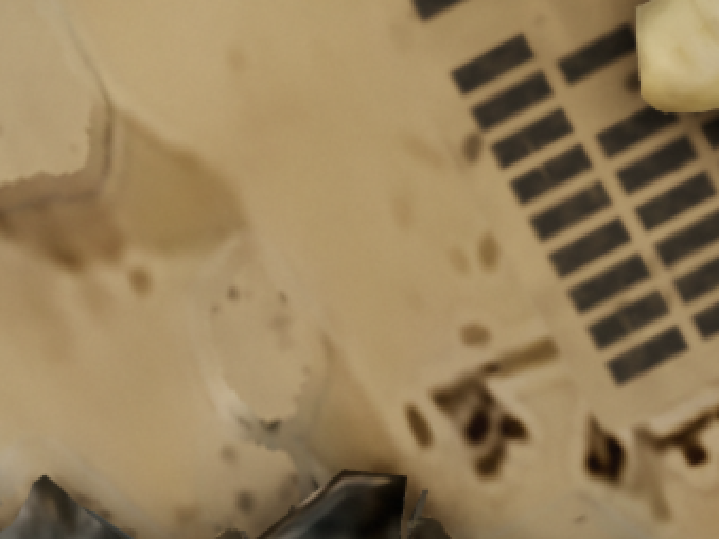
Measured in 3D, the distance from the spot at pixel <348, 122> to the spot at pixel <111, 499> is 6.2 cm.
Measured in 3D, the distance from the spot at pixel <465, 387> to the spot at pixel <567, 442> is 1.6 cm.
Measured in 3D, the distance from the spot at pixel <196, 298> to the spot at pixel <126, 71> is 3.3 cm.
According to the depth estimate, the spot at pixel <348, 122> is 10.3 cm from the camera.
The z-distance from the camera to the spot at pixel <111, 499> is 10.8 cm.
